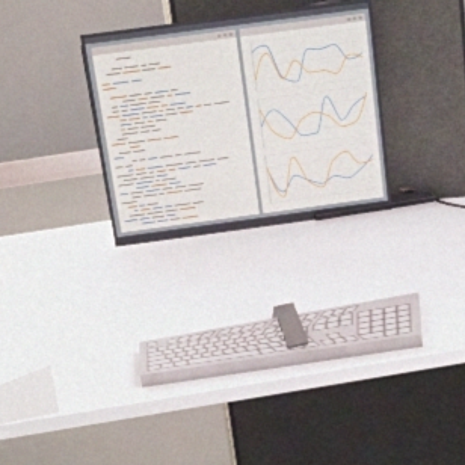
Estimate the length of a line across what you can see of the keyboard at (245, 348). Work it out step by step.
Actual span ≈ 39.9 cm
Edge pixels: (140, 366), (420, 319)
Span in the image = sqrt((420 - 140)^2 + (366 - 319)^2) = 284 px
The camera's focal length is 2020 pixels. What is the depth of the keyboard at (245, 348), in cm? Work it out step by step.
Depth = focal length * actual span / span in the image = 2020 * 39.9 / 284 = 283.8 cm
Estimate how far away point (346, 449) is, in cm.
353.4
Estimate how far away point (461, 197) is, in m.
3.315
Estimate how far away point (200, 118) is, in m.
3.180
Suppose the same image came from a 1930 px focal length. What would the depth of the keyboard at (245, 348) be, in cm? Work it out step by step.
Depth = focal length * actual span / span in the image = 1930 * 39.9 / 284 = 271.2 cm
